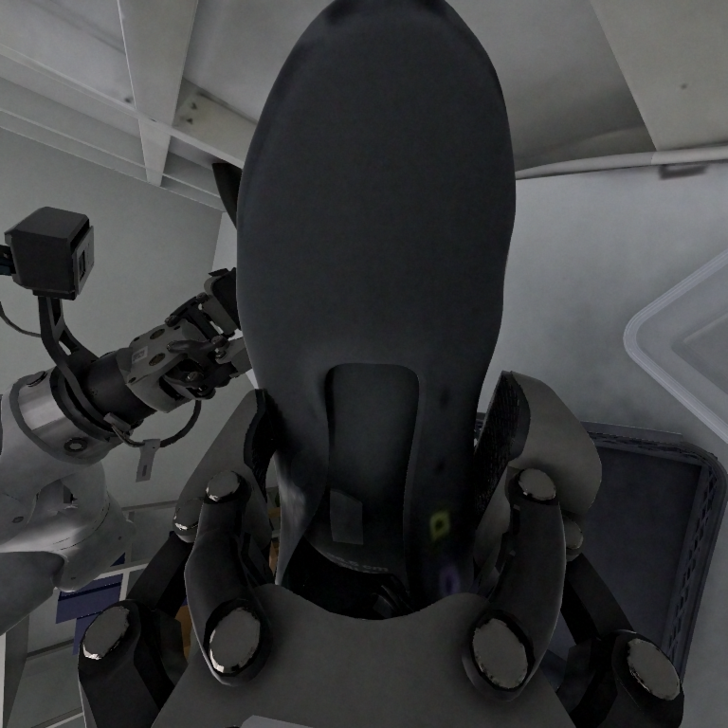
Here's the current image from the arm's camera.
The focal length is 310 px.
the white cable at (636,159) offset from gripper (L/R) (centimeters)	right 18.2
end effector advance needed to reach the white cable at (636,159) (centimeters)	18.0
